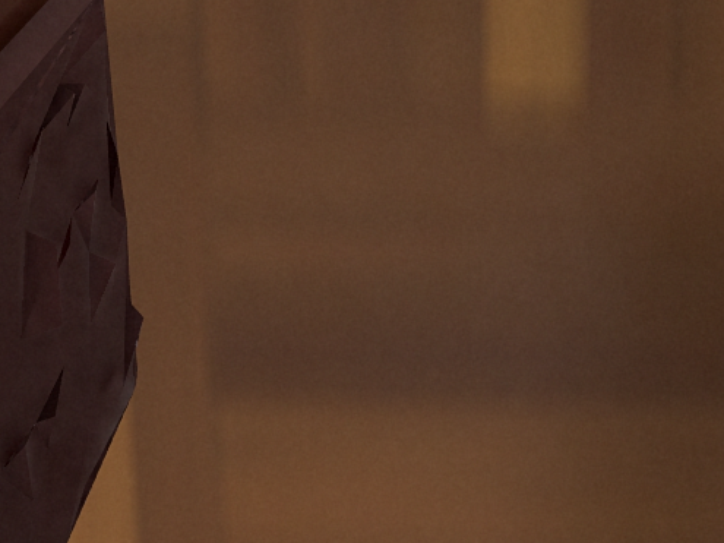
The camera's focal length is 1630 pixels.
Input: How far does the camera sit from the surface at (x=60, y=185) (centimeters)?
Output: About 7.0cm.
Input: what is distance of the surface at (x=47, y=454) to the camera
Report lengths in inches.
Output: Looks like 2.7in.
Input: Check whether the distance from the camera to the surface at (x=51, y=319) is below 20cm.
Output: Yep.
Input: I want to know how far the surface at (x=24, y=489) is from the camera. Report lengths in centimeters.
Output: It's 6.5cm away.
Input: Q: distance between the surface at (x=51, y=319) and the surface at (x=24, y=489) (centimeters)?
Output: Around 0.7cm, point to point.
